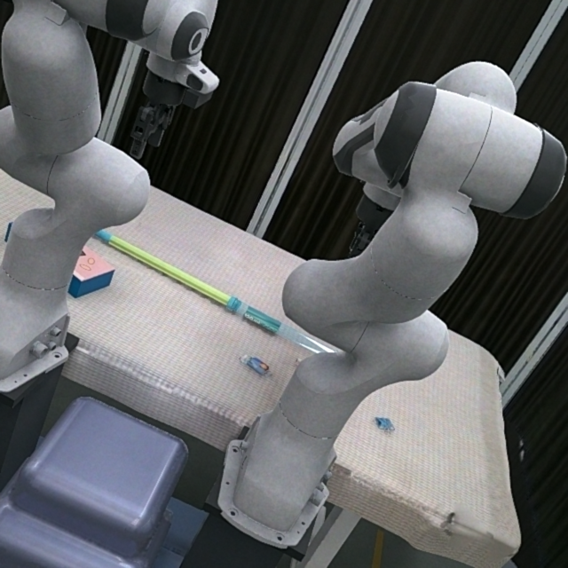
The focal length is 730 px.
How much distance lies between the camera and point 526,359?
2.213 meters

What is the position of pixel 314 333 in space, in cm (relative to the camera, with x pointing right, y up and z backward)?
(4.4, -7.1, -104.3)

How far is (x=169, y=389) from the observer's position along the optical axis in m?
1.316

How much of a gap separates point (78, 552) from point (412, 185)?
67.7cm

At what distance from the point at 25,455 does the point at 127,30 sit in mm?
901

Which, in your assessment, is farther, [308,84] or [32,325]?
[308,84]

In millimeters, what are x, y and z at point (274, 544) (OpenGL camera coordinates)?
(-14, -390, -1088)

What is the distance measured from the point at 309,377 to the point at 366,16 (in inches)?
52.59

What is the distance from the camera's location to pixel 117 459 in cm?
107.6

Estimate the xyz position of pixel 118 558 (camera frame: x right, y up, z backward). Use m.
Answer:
(-0.233, -0.387, -1.024)

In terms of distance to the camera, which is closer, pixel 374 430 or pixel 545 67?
pixel 374 430

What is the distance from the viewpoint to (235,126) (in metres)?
2.261

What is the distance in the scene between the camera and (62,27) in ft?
2.682

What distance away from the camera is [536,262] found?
2194 mm

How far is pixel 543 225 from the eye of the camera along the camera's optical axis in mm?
2177

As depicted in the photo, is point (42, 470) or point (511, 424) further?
point (511, 424)

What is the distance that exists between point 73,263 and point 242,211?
1.268 meters

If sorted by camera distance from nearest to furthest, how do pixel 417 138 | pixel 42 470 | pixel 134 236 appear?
pixel 417 138 → pixel 42 470 → pixel 134 236

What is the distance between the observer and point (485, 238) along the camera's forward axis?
2331 millimetres

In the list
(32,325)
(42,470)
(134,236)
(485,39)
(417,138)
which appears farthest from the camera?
(485,39)

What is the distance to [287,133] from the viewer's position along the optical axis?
223.8 centimetres

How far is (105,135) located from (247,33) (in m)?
0.573

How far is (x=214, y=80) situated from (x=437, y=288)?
0.685 meters
